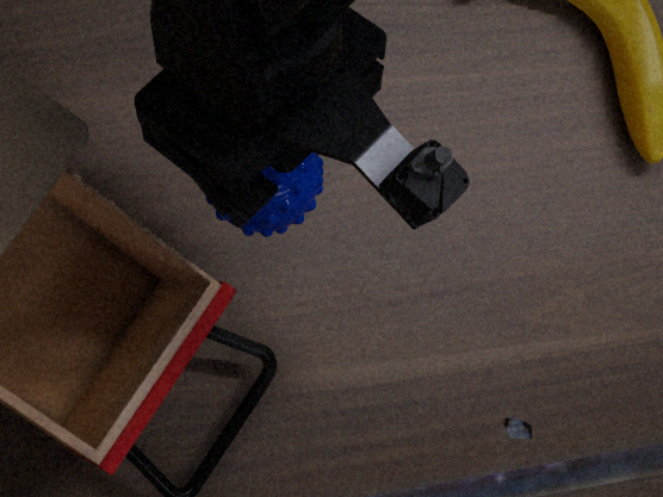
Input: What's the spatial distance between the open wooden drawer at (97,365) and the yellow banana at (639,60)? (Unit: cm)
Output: 38.3 centimeters
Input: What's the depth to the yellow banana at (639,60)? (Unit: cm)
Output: 81.4 centimeters
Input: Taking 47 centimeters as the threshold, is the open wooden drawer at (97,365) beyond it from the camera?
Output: yes
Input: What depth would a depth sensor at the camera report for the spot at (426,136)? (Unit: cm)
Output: 80.8 centimeters
